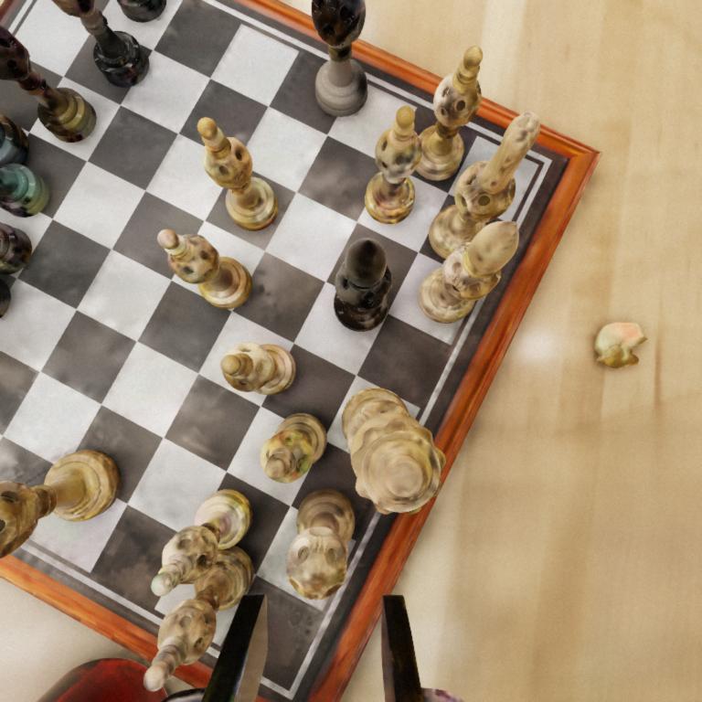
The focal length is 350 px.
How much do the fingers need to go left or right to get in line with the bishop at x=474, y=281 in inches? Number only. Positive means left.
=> -2.3
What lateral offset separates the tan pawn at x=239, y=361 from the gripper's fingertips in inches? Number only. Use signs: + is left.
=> +1.3
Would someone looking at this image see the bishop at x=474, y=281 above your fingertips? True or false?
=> true
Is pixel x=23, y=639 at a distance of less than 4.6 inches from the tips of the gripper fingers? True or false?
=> false
